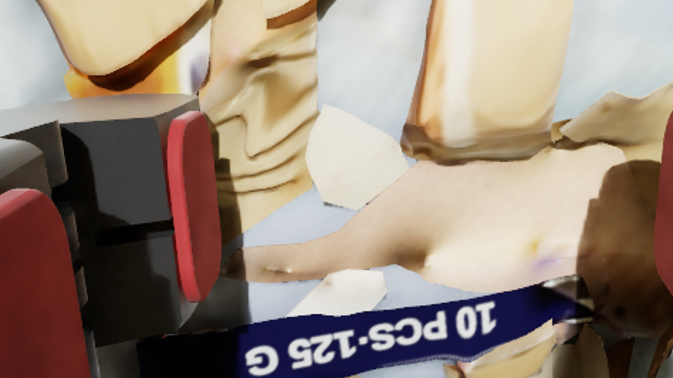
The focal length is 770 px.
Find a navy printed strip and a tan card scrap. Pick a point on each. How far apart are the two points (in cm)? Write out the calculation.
Navy printed strip: pixel (193, 358), depth ≈ 19.9 cm
Tan card scrap: pixel (504, 10), depth ≈ 18.1 cm
Gap in the image plane ≈ 11.5 cm
Depth gap = 19.9 - 18.1 = 1.8 cm
Straight-line distance = √(gap in the image plane² + depth gap²) = √(11.5² + 1.8²) = 11.6 cm
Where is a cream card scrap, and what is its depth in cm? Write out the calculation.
Position in the image: (362, 172)
Edge pixels: (332, 204), (371, 126)
Apparent size = √((371 - 332)² + (204 - 126)²) = 87 px
Physical size ≈ 2.2 cm
Distance = focal length · physical size / apparent size = 770 · 2.2 / 87 = 19.5 cm
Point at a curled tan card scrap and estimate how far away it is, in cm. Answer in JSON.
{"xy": [506, 365], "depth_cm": 22.1}
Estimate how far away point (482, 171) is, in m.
0.205
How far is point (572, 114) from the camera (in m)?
0.208
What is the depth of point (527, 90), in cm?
17.6
